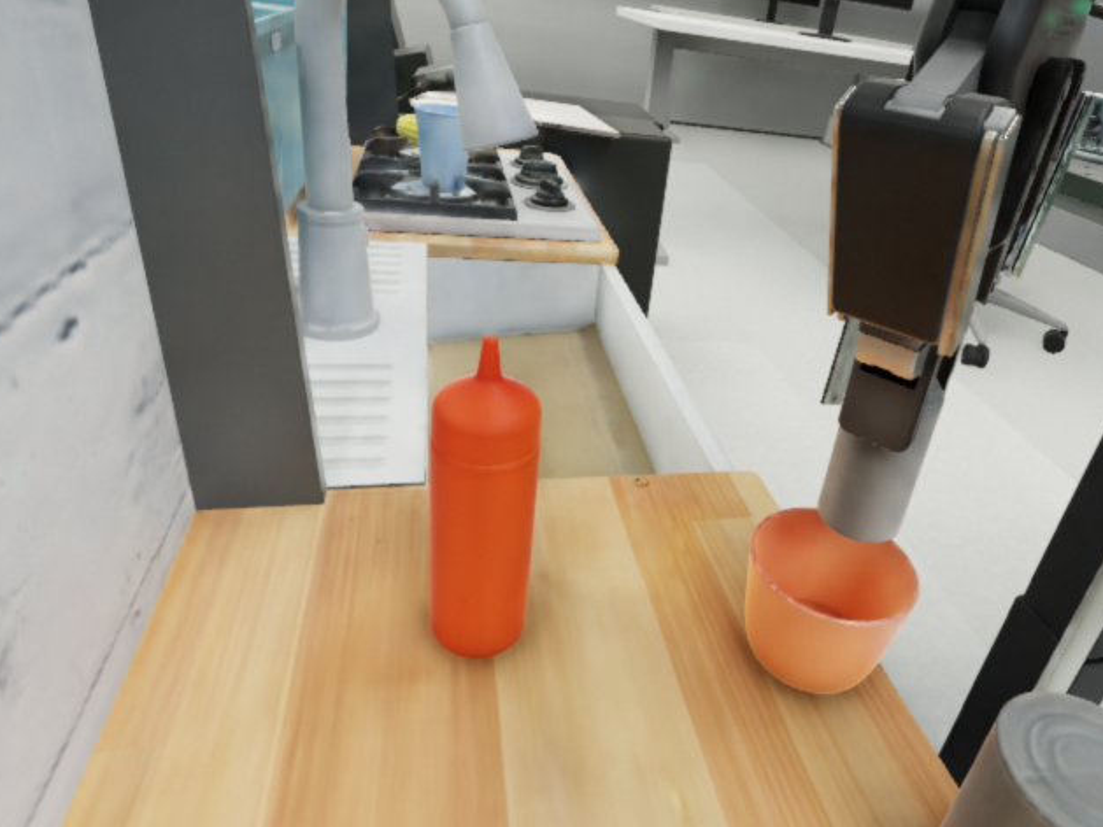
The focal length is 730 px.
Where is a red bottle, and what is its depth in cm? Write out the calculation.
Pixel: (472, 501)
Opposite edges: (429, 494), (536, 500)
Size in the image = sqrt((536 - 429)^2 + (500 - 494)^2) = 107 px
Actual size: about 3.2 cm
Depth = focal length * actual size / size in the image = 730 * 3.2 / 107 = 21.8 cm
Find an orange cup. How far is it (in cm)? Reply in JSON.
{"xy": [798, 594], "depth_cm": 28.6}
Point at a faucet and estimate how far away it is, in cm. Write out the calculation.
Pixel: (348, 303)
Opposite edges: (335, 212), (341, 341)
Size in the image = sqrt((341 - 335)^2 + (341 - 212)^2) = 129 px
Actual size: about 7.4 cm
Depth = focal length * actual size / size in the image = 730 * 7.4 / 129 = 41.9 cm
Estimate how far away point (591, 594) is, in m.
0.278
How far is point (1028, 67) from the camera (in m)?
0.154
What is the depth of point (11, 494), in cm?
16.4
